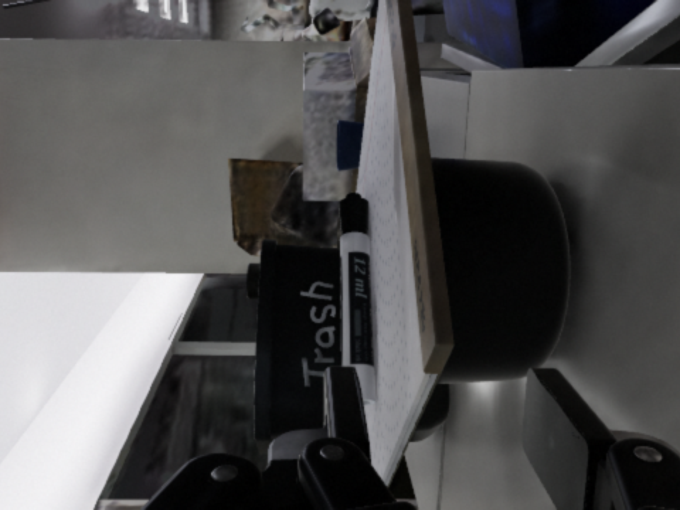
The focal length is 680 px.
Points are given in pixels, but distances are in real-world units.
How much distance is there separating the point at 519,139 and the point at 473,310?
0.14 meters

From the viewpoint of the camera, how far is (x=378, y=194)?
0.34 metres

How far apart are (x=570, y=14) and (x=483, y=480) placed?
0.39 meters

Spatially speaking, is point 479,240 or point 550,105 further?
point 550,105

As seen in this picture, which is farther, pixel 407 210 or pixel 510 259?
pixel 510 259

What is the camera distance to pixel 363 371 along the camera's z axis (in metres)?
0.35

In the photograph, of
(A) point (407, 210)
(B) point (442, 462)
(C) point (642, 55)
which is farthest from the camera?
(B) point (442, 462)

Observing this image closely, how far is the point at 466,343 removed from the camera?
33.0cm

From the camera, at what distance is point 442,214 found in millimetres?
324

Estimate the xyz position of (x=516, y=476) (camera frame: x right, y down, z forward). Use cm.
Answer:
(10.7, 13.5, 42.3)

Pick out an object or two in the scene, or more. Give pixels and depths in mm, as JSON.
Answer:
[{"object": "marker", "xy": [359, 313], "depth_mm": 363}, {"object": "lined paper", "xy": [407, 265], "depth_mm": 253}]

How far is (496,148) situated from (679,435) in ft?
0.87

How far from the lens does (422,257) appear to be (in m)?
0.22

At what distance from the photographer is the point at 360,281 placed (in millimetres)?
371

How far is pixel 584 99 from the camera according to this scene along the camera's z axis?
0.33 metres

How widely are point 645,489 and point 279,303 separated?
1.665 feet

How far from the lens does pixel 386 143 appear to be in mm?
318

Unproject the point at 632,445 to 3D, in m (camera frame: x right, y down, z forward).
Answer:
(0.052, 0.034, 0.124)
